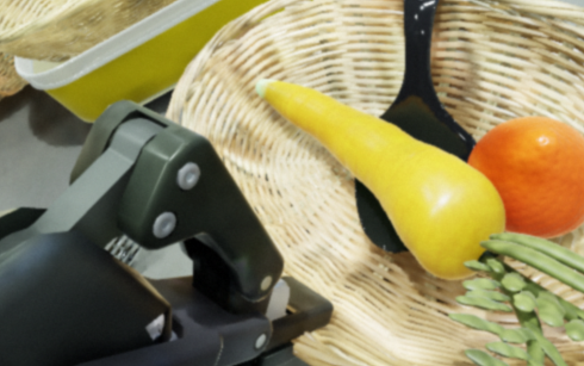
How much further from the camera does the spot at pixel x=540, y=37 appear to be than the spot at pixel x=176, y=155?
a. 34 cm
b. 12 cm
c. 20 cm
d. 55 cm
b
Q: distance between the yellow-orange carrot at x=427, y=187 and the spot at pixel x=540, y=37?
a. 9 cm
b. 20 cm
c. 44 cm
a
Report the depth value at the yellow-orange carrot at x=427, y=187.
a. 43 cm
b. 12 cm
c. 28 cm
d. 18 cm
d
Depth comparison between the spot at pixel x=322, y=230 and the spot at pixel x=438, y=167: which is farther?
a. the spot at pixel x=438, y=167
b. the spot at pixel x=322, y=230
b
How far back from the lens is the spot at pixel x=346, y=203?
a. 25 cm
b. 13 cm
a
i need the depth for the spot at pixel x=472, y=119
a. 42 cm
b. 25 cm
b
